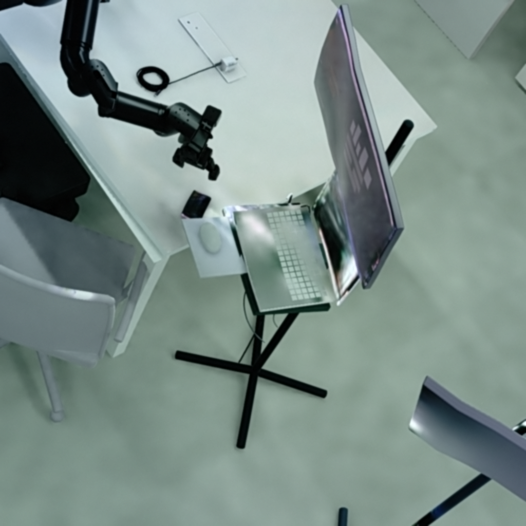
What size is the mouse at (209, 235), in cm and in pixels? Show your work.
Physical span ≈ 9.2 cm
Edges: (204, 222), (216, 252)
Apparent span = √((216 - 204)² + (252 - 222)²) = 32 px
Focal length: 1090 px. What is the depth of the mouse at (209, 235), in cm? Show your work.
Distance = focal length × physical span / apparent span = 1090 × 9.2 / 32 = 313.4 cm
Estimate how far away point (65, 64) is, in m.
2.807
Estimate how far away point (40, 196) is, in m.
3.660
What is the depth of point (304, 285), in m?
3.038
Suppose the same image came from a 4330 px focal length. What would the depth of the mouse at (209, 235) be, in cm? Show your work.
Distance = focal length × physical span / apparent span = 4330 × 9.2 / 32 = 1244.9 cm
